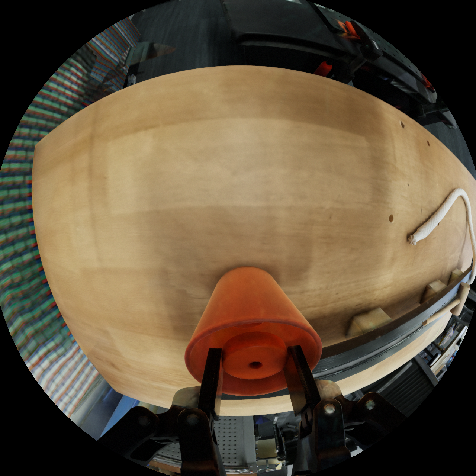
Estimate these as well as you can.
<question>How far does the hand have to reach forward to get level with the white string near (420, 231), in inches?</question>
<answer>2.5 inches</answer>
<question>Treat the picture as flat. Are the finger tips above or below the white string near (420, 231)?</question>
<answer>below</answer>
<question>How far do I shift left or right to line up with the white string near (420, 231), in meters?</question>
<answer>0.230 meters to the right</answer>
